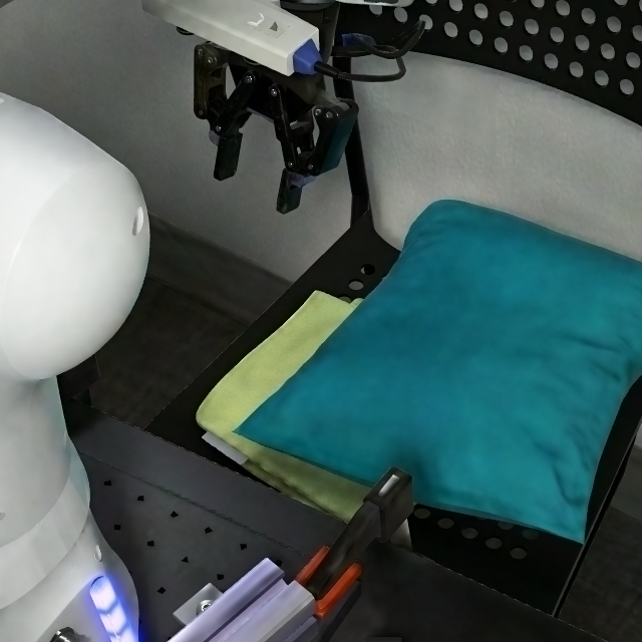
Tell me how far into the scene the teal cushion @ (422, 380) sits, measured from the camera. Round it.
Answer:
about 5 ft
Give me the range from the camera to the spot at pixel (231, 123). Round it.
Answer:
about 5 ft
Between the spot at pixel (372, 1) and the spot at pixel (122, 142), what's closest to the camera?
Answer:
the spot at pixel (372, 1)
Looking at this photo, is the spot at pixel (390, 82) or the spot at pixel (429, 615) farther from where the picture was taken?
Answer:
the spot at pixel (390, 82)
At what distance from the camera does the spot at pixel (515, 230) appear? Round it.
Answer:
about 5 ft
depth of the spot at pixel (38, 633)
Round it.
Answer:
about 3 ft
